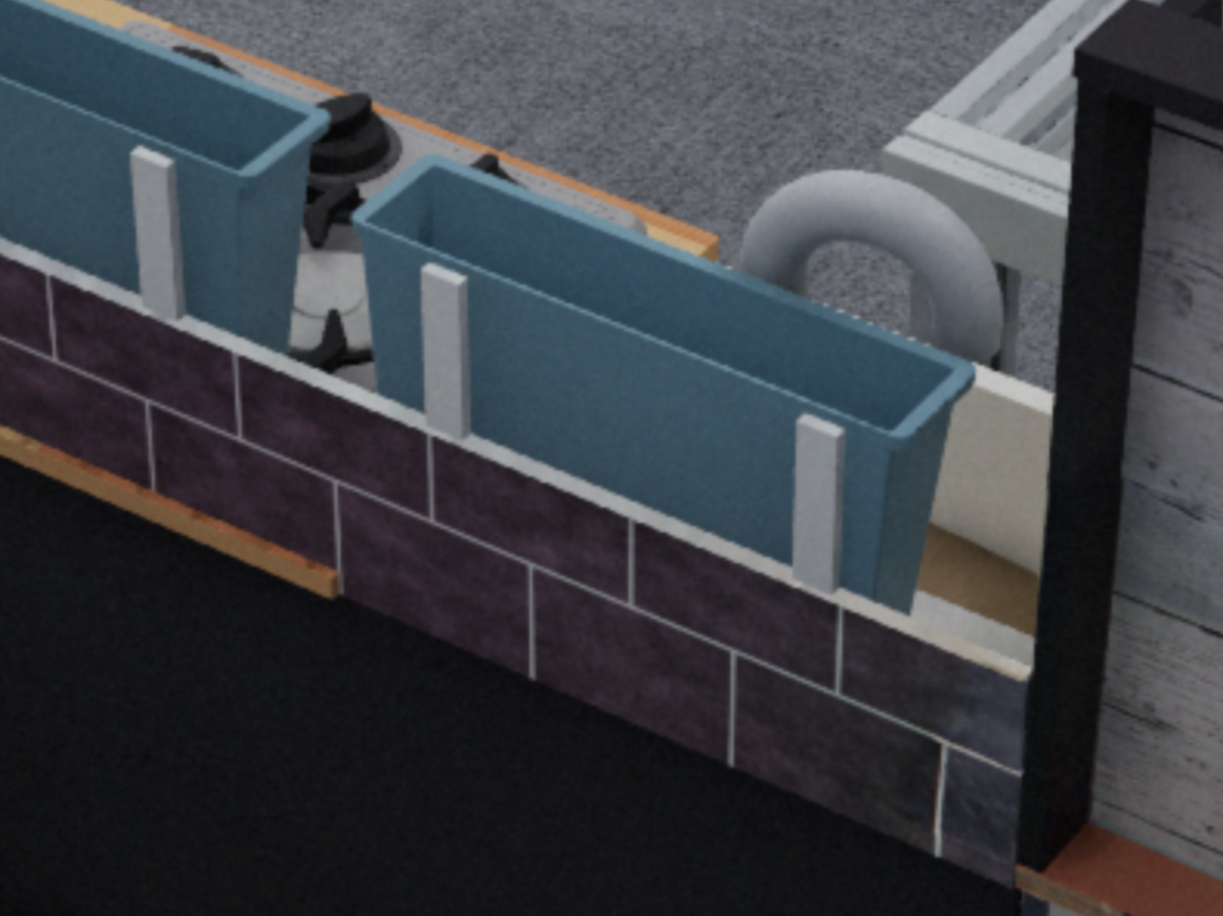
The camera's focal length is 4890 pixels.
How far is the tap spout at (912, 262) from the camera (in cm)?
185.5
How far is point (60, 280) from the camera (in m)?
1.99
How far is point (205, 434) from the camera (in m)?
2.00
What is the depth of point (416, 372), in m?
1.91
